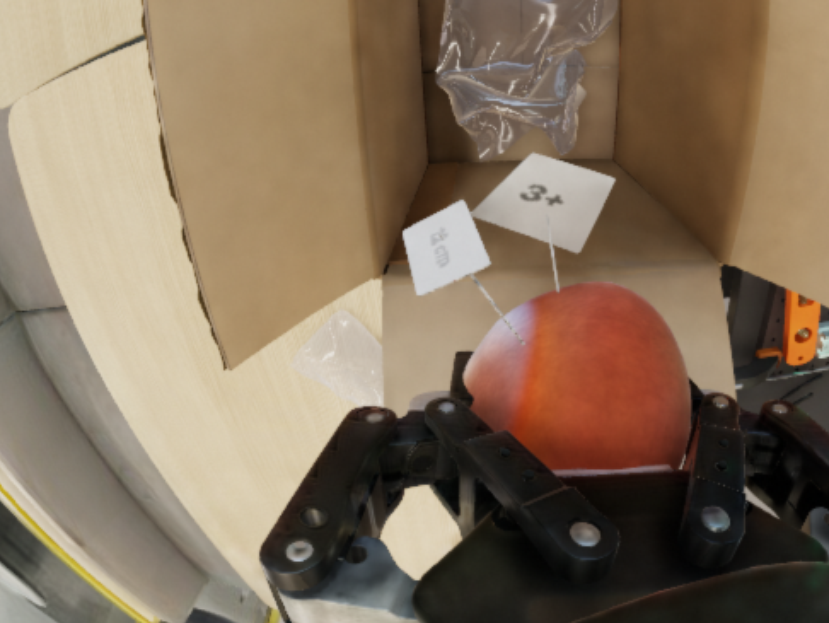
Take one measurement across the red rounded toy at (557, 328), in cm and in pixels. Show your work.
Physical span ≈ 5.6 cm
Edge pixels: (467, 364), (642, 296)
Span in the image = √((642 - 467)² + (364 - 296)²) = 188 px
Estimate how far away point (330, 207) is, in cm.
21.0
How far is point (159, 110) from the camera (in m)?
0.12
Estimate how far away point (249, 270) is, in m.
0.18
